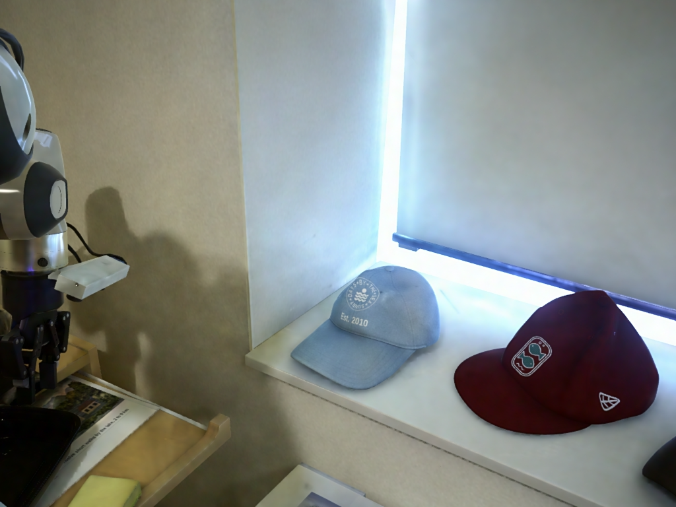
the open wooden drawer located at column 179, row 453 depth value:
92 centimetres
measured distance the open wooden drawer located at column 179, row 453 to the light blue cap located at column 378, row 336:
32 centimetres
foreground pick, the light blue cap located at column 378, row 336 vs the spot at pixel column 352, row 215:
The light blue cap located at column 378, row 336
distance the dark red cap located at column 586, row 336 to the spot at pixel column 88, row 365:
76 centimetres
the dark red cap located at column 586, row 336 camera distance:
89 centimetres
